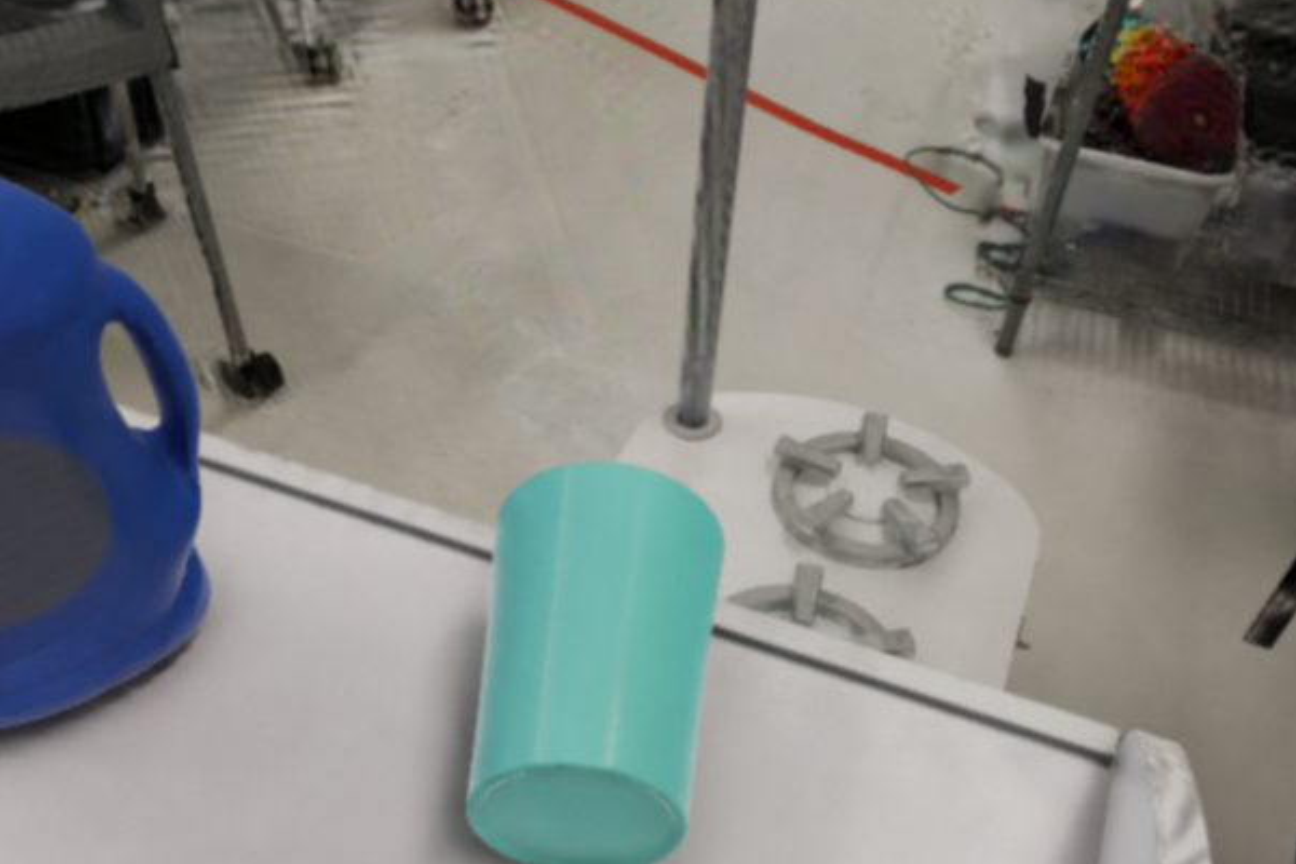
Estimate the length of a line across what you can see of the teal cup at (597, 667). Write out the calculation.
Physical size ≈ 4.1 cm
Endpoints: (486, 653), (703, 682)
Size in pixels = √((703 - 486)² + (682 - 653)²) = 219 px
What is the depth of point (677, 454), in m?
0.906
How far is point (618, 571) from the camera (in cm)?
23.4
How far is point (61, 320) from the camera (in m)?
0.207
